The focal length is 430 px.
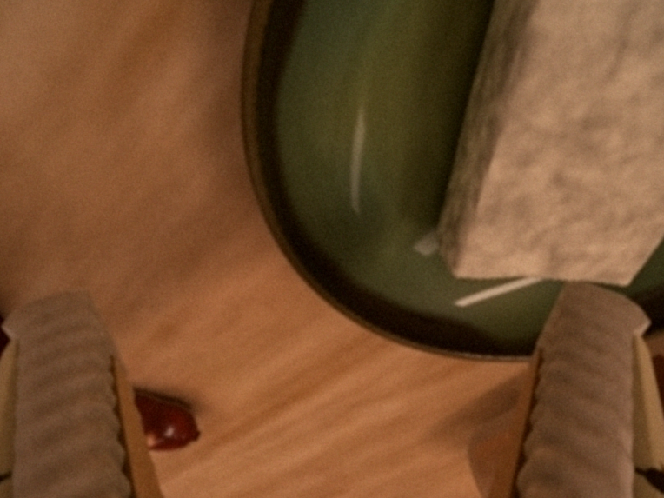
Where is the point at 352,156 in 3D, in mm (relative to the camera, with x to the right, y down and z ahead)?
(7, -33, 153)

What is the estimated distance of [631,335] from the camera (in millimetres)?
80

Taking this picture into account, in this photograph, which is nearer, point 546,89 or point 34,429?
point 34,429

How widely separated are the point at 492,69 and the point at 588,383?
0.282 feet

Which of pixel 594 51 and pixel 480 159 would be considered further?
pixel 480 159

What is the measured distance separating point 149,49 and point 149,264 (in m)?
0.102

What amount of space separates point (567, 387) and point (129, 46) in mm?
162

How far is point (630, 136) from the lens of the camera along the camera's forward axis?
11.9 cm

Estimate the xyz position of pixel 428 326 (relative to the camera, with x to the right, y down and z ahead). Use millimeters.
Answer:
(41, 33, 185)

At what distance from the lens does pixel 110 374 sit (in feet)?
0.278

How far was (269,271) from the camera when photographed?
0.709ft

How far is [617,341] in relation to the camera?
0.075 meters

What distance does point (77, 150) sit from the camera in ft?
0.571

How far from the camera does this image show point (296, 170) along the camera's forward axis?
0.145m

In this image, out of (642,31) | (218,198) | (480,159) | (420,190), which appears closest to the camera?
(642,31)

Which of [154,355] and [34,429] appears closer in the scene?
[34,429]

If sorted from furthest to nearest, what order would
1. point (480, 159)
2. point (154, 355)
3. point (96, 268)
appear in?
point (154, 355)
point (96, 268)
point (480, 159)

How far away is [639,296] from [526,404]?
5.51 inches

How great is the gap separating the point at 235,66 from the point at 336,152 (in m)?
0.048

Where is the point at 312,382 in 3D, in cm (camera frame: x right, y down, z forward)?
(-1.3, 8.6, 27.8)

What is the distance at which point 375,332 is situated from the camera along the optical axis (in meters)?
0.172

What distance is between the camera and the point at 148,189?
0.185 metres

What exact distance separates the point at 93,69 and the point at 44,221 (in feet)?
0.263
